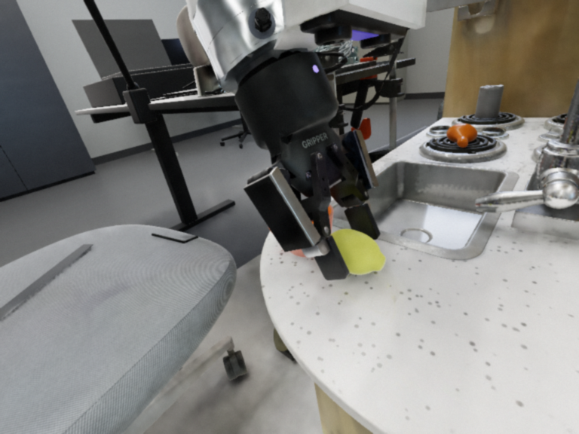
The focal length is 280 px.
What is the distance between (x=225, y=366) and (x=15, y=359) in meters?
0.493

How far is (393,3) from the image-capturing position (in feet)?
0.534

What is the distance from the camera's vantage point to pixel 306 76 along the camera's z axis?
198 mm

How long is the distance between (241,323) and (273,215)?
0.848m

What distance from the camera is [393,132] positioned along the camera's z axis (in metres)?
0.753

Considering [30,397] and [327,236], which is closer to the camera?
[327,236]

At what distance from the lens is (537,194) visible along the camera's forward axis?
257mm

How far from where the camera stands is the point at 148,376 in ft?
1.044

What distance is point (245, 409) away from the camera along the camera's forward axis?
70.7cm

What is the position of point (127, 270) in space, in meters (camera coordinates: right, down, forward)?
(-0.276, 0.091, 0.484)

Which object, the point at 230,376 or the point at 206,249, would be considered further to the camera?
the point at 230,376

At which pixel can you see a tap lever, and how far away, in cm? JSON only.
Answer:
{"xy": [563, 183], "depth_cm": 24.3}

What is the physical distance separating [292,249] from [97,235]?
1.967 feet

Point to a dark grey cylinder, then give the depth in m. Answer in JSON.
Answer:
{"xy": [488, 93], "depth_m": 0.586}

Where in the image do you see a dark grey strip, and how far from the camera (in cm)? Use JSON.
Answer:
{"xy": [11, 303], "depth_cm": 44.0}

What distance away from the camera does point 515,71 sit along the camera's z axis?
0.621m

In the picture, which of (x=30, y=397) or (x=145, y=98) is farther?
(x=145, y=98)

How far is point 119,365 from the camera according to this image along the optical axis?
1.031 feet

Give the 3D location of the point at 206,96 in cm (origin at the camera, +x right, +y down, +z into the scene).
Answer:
(-17.8, -26.1, 61.1)

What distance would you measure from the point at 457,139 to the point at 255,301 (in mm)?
818
